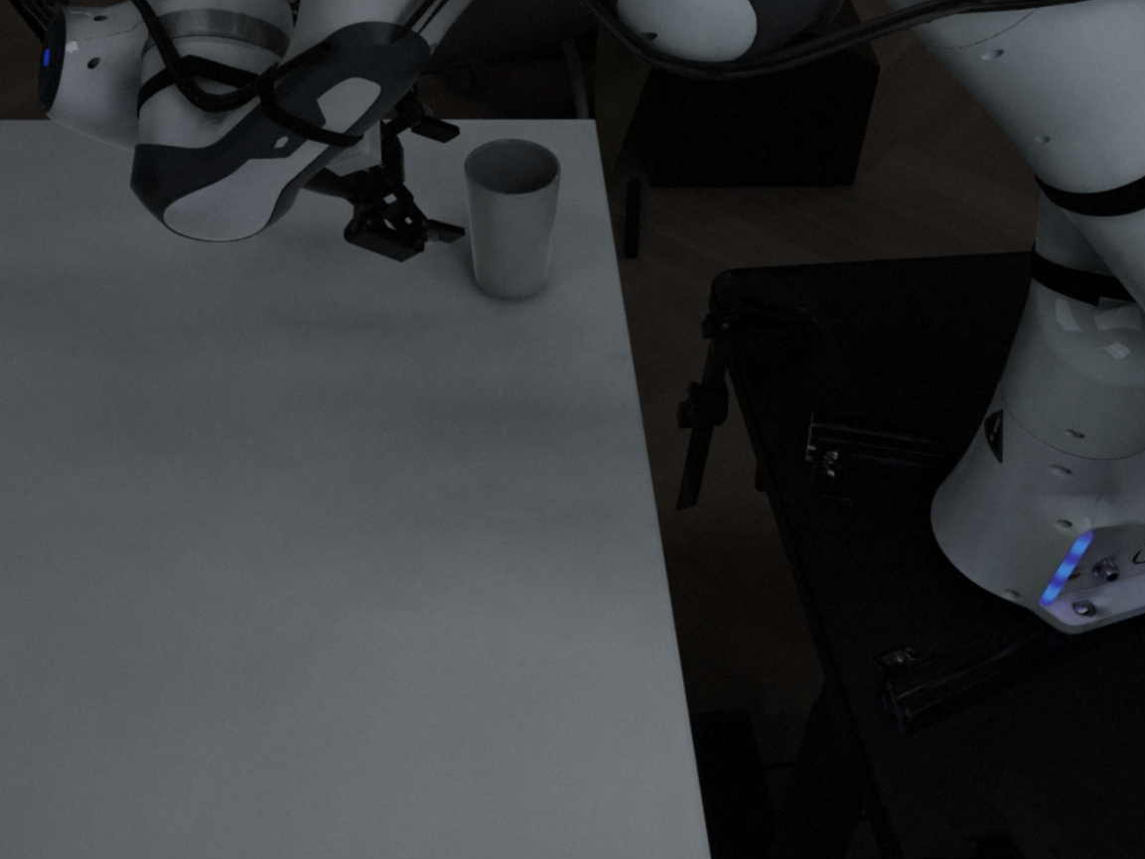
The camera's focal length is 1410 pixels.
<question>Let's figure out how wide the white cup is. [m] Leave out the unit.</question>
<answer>0.08</answer>
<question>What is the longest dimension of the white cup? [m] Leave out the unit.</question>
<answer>0.14</answer>
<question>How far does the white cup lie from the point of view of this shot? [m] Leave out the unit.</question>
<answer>1.24</answer>
